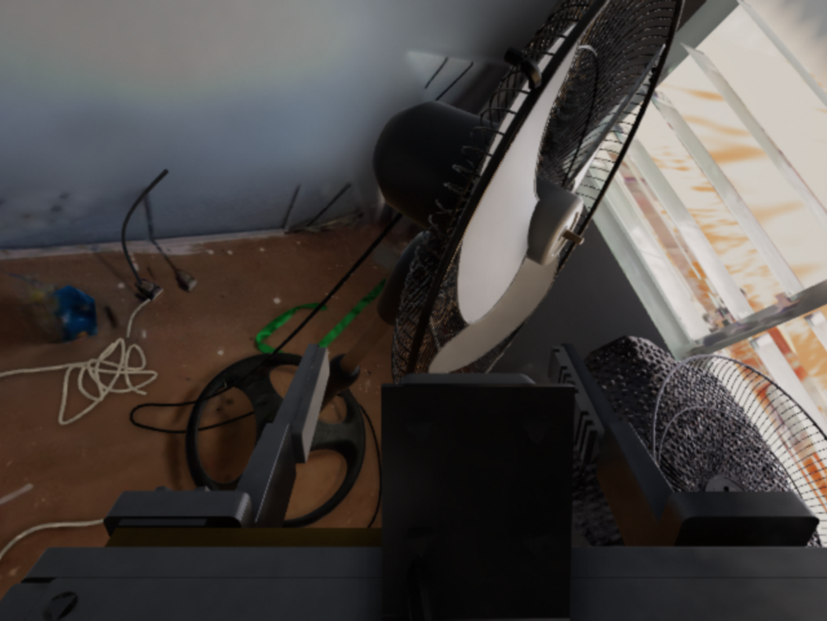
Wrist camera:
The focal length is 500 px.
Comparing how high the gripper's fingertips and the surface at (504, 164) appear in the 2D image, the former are lower.
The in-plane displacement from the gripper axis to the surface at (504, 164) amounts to 2 inches to the right and 1 inch up.
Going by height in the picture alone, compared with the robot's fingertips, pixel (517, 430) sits lower.
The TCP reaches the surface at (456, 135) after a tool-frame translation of 1 inch to the right, 1 inch up and 12 inches forward.
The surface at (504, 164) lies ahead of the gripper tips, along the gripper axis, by 7 inches.
